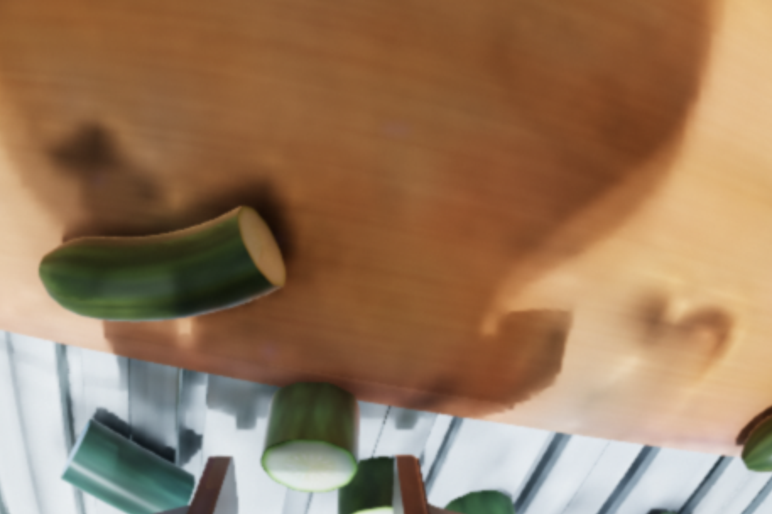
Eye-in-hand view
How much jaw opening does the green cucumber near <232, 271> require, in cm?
2.2

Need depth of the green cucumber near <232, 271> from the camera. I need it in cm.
14.4

